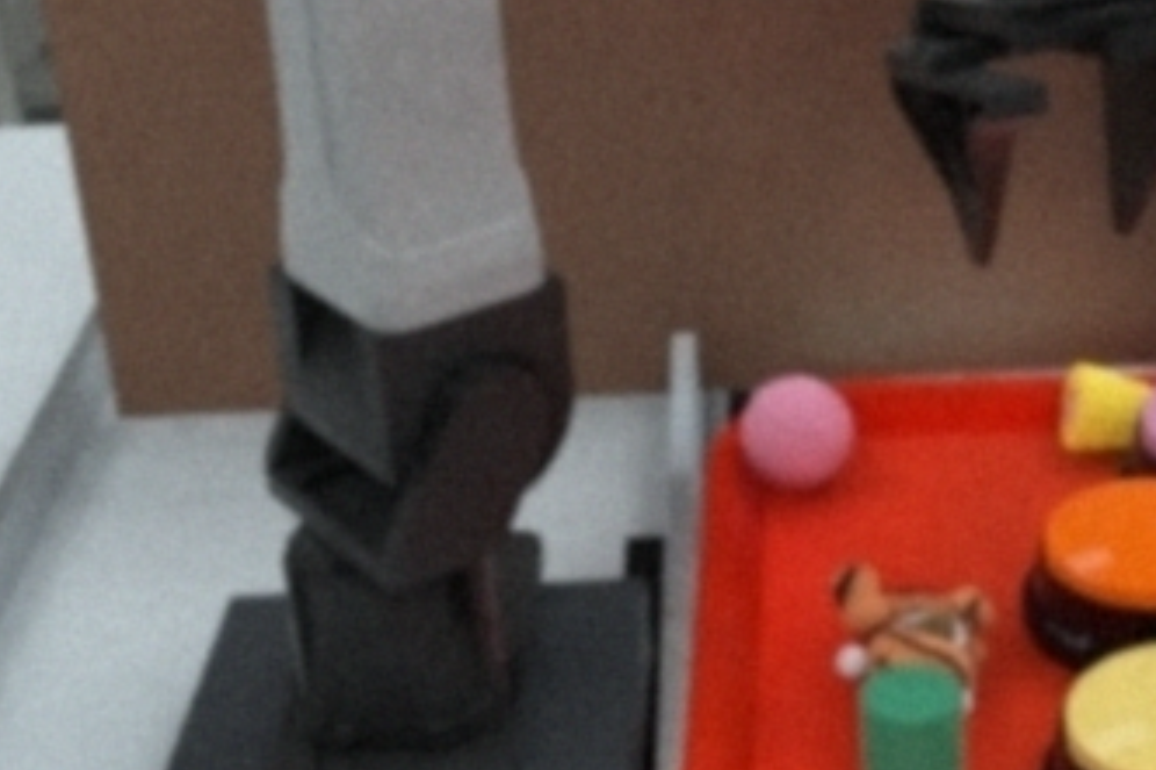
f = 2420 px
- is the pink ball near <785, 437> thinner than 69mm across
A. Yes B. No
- A.
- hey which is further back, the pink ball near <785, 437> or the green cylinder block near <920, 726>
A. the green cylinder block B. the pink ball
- B.
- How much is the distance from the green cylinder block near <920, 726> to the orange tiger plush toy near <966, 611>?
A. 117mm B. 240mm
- A.
